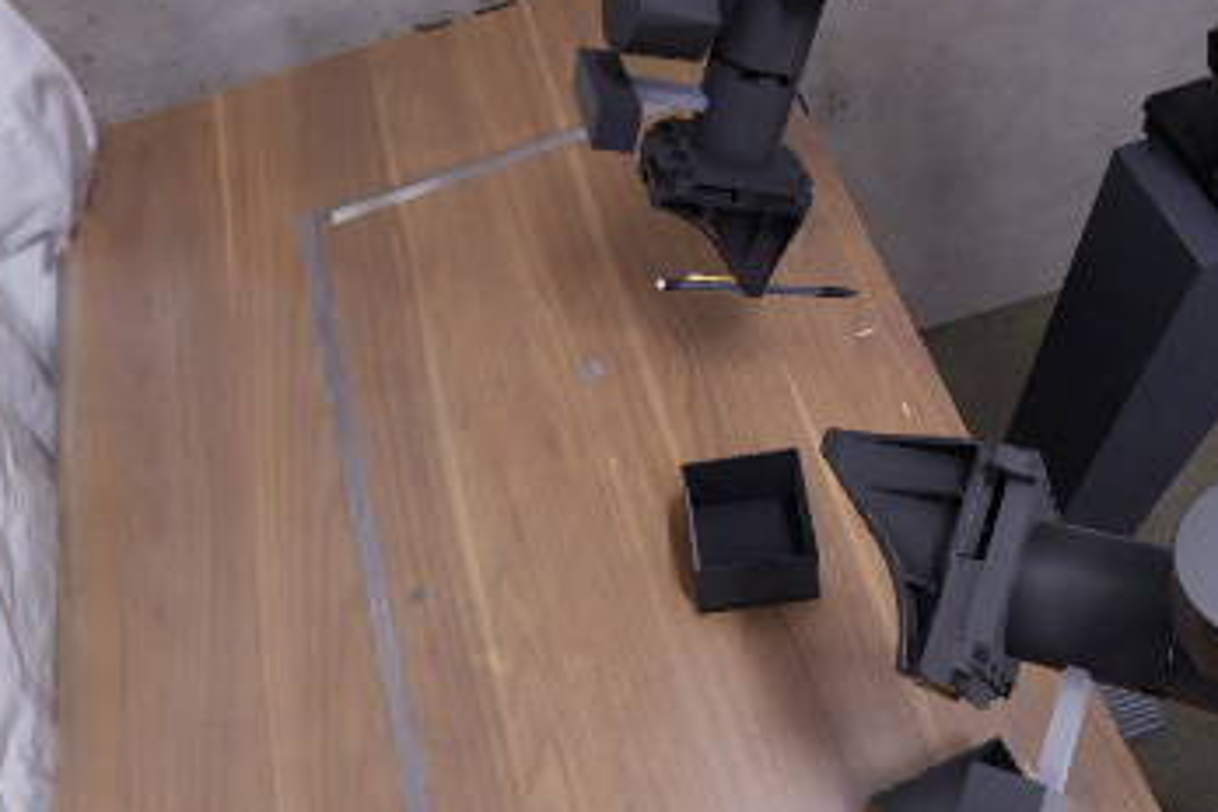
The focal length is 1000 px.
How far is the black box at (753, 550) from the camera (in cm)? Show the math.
Real span: about 10.7 cm
Opposite edges: (741, 455), (761, 604)
Apparent span = sqrt((761 - 741)^2 + (604 - 455)^2) = 150 px
Distance from the camera = focal length * real span / apparent span = 1000 * 10.7 / 150 = 71.3 cm
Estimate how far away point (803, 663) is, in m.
0.704
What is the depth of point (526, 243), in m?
0.919
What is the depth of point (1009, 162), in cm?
149.8
